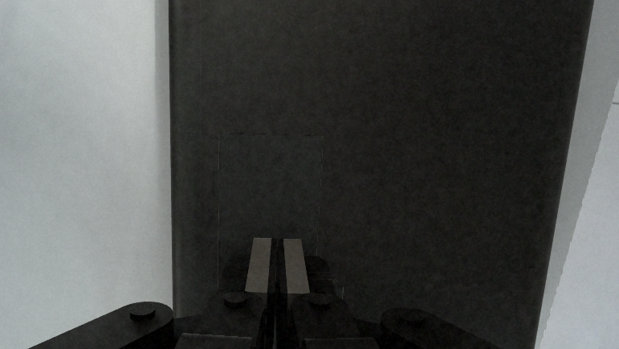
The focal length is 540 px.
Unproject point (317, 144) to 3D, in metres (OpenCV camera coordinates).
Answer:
(0.002, -0.009, 0.169)

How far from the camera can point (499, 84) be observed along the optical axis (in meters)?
0.168

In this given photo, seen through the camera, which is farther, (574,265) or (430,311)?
(574,265)

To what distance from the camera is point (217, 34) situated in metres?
0.159

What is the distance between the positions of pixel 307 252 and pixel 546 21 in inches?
3.96

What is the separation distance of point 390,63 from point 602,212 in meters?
1.071

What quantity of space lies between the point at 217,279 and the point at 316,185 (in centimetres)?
4.6

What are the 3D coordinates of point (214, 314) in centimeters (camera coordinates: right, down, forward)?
(-1.9, 2.8, 10.8)

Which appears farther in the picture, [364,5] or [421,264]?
[421,264]

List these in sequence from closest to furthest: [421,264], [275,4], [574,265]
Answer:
[275,4] → [421,264] → [574,265]

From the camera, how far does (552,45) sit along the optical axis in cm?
16.6

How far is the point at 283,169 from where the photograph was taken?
0.170m

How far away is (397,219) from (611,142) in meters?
1.026

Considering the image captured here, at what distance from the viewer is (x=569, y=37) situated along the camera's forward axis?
166 mm

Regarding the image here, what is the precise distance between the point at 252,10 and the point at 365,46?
0.035 m

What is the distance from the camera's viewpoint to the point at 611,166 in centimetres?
106.0

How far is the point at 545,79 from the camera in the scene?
0.168m

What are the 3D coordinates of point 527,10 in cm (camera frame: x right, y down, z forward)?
(6.4, -4.8, 16.3)

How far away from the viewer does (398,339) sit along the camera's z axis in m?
0.104

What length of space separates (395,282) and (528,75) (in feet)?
0.253

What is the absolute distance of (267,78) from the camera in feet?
0.536

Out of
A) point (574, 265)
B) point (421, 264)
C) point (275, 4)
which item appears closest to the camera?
point (275, 4)

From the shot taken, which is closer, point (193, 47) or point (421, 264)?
point (193, 47)
